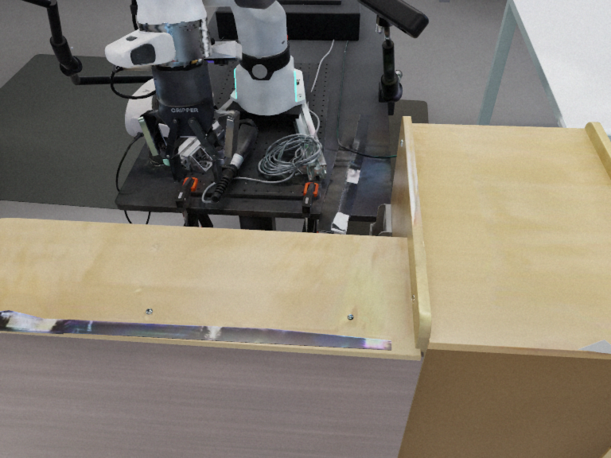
i need the depth for the coiled grey cable @ (315, 156)
Around 112.1 cm.
i need the depth for the spot at pixel (271, 114)
Estimated at 124.5 cm.
Measure the straight-line distance from the coiled grey cable @ (315, 156) to the spot at pixel (279, 329).
They're about 62.6 cm apart.
Depth to the spot at pixel (298, 228), please.
Roughly 205.1 cm.
